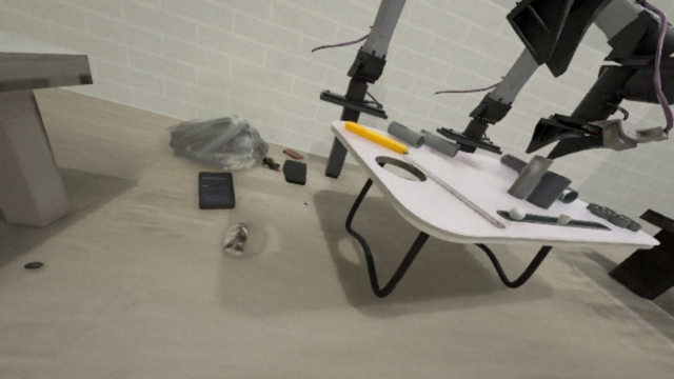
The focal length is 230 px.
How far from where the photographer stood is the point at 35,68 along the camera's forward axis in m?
0.27

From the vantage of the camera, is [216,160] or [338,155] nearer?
[216,160]

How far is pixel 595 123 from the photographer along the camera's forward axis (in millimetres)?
454

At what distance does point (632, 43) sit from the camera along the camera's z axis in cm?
42.6

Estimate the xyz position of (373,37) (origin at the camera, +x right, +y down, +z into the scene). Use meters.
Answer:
(0.101, -0.422, 0.629)

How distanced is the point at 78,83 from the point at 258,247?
370mm

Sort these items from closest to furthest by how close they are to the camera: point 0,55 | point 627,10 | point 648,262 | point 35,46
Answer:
point 0,55 < point 35,46 < point 627,10 < point 648,262

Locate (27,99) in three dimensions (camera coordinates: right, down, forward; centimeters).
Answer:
(-43.1, -12.6, 31.7)

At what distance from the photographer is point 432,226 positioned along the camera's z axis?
226 mm

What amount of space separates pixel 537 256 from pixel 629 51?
43.6 centimetres

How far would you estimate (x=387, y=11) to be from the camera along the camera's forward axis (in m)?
0.59

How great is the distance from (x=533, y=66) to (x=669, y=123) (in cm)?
37.7

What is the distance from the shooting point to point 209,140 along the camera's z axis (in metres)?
0.66

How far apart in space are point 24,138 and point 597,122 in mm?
973

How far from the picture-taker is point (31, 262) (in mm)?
320

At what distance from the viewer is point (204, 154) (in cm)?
65.6

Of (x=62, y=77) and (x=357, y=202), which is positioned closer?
(x=62, y=77)

